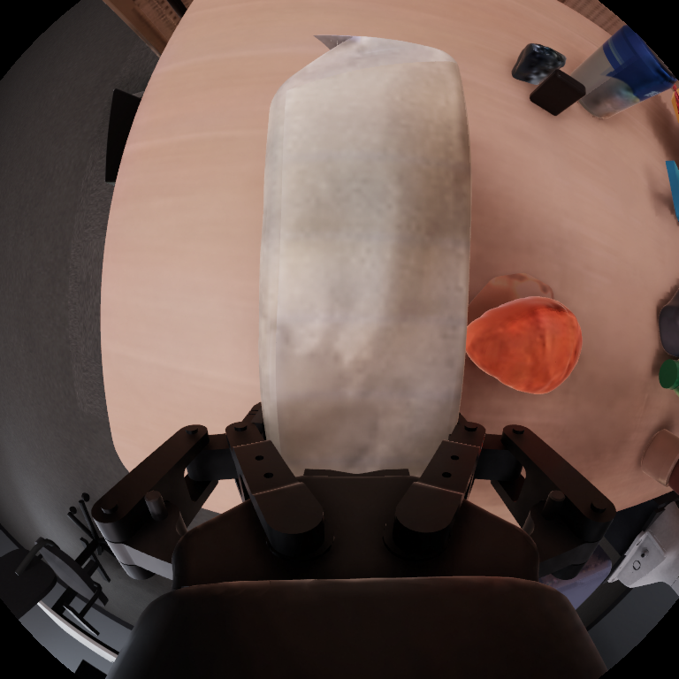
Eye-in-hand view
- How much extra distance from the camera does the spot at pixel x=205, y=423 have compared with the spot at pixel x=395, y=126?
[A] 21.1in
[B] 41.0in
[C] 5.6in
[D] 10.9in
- C
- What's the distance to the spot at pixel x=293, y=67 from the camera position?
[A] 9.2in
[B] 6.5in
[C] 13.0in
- B
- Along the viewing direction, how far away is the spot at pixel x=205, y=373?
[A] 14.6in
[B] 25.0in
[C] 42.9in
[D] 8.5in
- D
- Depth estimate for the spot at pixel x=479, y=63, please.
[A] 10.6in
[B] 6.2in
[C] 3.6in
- B
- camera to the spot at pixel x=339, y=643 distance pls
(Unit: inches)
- 0.6in
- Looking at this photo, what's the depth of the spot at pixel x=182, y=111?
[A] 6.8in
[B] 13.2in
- A
